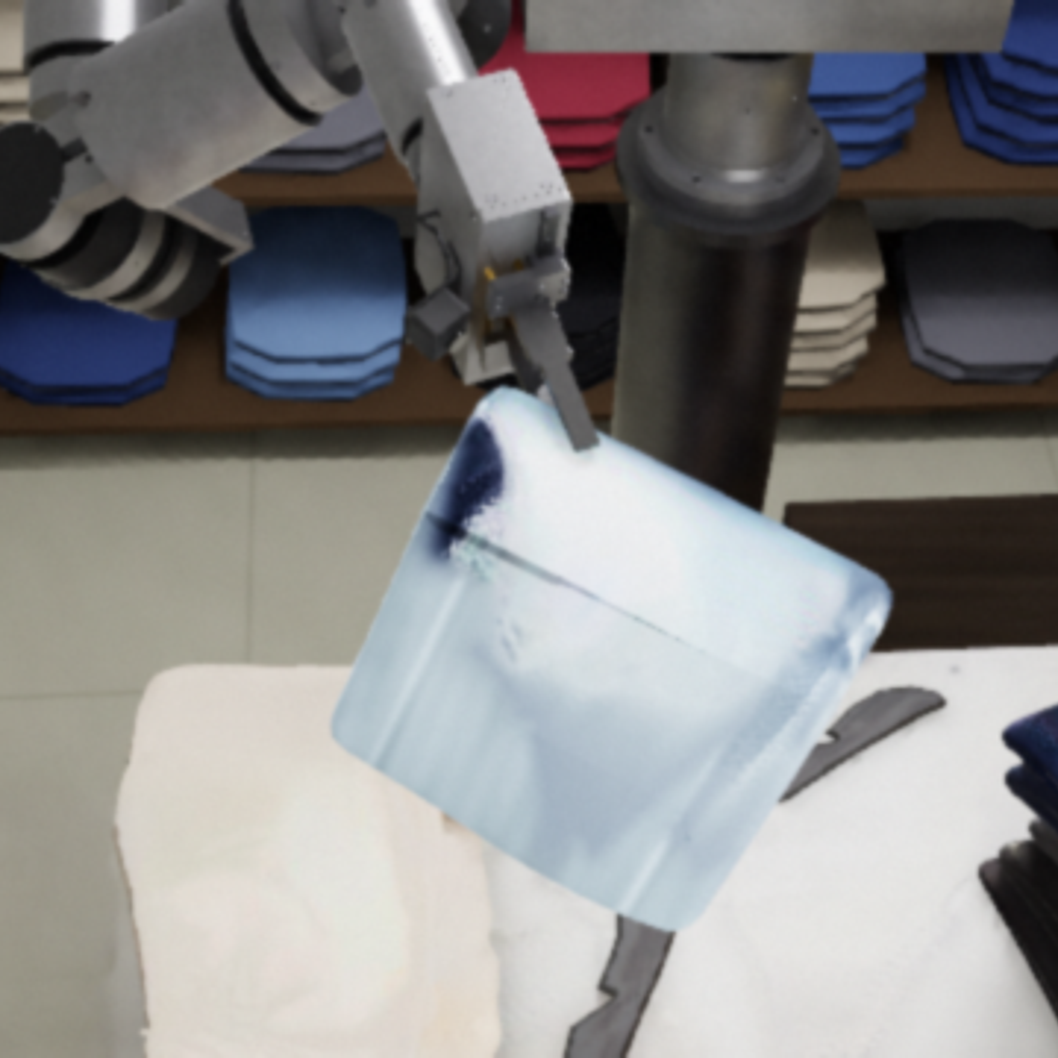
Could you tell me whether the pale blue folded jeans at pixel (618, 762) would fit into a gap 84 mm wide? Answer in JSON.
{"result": false}
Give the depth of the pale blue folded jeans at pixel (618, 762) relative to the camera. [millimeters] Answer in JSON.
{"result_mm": 954}
